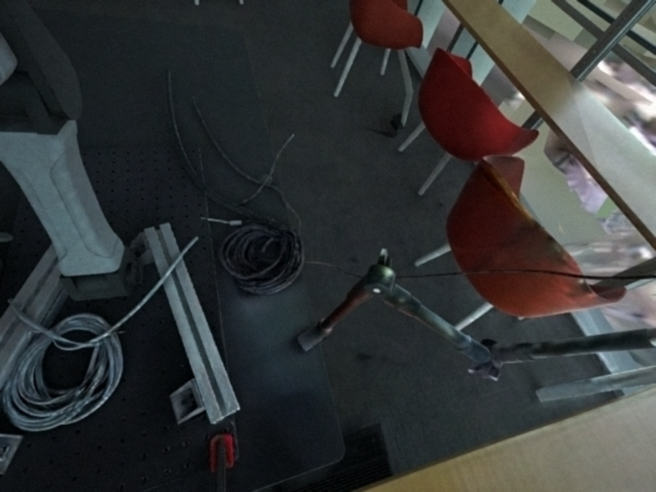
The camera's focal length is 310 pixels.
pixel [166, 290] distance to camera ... 19.1 inches
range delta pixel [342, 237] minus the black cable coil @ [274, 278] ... 43.9 inches
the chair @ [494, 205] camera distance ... 38.1 inches
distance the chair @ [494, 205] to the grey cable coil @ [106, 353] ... 40.3 inches
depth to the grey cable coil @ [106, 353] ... 17.6 inches
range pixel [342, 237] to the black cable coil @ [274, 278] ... 44.6 inches
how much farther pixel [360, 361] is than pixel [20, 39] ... 43.8 inches
